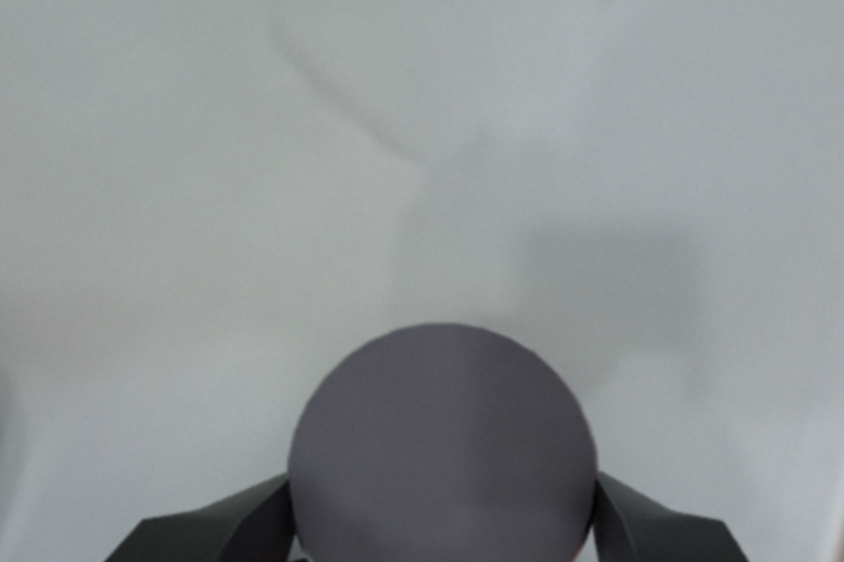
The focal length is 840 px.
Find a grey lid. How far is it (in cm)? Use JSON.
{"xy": [440, 540], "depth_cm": 12.4}
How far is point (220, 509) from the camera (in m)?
0.11
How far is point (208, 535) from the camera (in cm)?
9.7
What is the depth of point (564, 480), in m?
0.13
